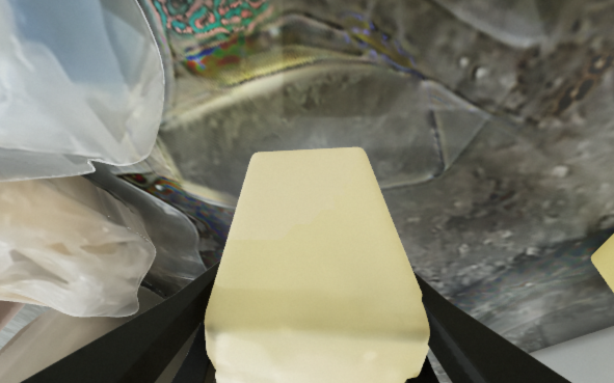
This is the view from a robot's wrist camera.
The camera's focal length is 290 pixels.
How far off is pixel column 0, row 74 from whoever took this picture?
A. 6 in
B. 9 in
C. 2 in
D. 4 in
A
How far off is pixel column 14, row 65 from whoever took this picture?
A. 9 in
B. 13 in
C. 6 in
C
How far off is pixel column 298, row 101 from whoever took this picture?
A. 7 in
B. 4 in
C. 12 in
A
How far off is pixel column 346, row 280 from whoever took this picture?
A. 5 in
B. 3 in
B
